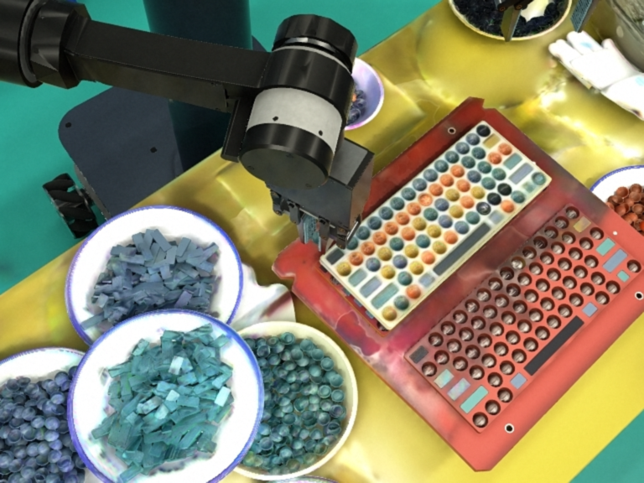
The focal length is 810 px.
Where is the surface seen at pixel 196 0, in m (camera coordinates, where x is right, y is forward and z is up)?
(-0.171, 1.112, 0.329)

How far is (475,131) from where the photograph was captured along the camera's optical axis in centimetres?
101.6

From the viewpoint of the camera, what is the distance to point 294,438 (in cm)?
94.0

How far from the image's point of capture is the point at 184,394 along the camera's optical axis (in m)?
0.92

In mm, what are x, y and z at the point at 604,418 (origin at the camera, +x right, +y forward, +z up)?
(334, 964, -210)

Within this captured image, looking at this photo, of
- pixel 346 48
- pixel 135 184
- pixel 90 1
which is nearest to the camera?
pixel 346 48

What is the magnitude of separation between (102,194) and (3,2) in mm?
1110

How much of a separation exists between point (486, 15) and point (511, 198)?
369mm

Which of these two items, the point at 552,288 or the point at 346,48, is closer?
the point at 346,48

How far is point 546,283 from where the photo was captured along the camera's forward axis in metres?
0.95

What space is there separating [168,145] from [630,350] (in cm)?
101.2

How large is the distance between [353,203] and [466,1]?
0.64 meters

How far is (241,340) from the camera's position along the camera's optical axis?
94.0 cm

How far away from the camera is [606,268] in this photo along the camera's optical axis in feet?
3.13

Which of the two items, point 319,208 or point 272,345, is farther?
point 272,345

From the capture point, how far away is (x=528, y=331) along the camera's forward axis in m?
0.92

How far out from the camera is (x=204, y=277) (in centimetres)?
101.0
